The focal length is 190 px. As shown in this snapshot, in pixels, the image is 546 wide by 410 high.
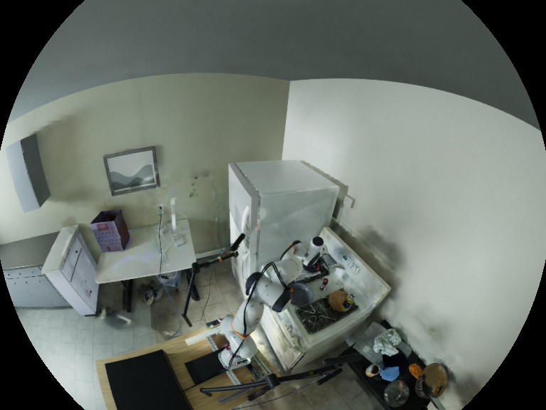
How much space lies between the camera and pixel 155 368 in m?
0.70

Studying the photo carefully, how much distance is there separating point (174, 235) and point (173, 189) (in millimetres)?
808

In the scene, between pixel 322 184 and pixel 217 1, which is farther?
pixel 322 184

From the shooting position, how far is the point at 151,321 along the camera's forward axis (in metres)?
1.62

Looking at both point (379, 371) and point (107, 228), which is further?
point (107, 228)

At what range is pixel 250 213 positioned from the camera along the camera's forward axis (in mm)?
1244

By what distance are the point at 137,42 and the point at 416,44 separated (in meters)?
1.08

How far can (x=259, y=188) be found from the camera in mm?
1316

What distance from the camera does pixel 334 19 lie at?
374mm

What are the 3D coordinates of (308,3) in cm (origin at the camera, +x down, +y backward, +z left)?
(-54.5, -30.5, -9.5)

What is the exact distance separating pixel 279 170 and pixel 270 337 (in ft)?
5.26

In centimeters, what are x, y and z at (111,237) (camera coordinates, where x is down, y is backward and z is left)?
(33.7, -148.4, 167.9)

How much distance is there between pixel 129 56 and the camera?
24.04 inches

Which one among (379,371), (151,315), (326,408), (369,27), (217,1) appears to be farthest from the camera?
(151,315)

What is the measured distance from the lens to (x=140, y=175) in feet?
5.64

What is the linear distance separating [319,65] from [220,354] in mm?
1999

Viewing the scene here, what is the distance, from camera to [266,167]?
5.603 ft
